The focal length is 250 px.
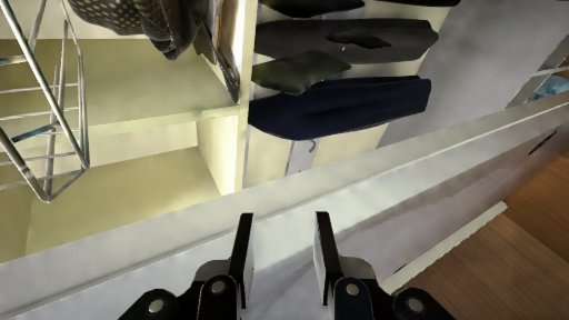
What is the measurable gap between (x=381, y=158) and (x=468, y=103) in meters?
0.972

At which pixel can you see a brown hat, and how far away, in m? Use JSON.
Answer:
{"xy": [178, 11], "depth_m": 0.318}

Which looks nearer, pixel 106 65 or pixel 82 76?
pixel 82 76

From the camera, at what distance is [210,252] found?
0.570ft

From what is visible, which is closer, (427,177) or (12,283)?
(12,283)

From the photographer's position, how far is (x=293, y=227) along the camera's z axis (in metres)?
0.200

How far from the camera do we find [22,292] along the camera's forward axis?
15.1cm

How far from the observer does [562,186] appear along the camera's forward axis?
1147 millimetres

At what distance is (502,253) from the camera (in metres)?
1.421

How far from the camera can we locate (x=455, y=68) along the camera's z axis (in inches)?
40.45

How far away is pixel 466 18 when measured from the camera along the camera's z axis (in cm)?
95.6

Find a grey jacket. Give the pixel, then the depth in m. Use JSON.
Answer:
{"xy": [302, 49], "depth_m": 0.650}

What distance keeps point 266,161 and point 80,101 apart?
774mm

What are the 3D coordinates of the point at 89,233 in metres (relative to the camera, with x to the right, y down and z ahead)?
(-0.425, 0.161, 0.544)

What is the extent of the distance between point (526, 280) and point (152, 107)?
1.943 metres

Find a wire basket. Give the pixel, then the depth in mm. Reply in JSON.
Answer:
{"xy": [31, 180], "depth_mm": 179}

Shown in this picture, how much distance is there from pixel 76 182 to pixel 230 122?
1.555 feet

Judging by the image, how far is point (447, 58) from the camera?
1043 millimetres

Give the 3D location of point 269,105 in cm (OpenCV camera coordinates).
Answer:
(-4.3, -15.9, 72.3)

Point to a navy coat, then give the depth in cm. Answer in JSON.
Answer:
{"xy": [378, 100], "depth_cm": 86.2}
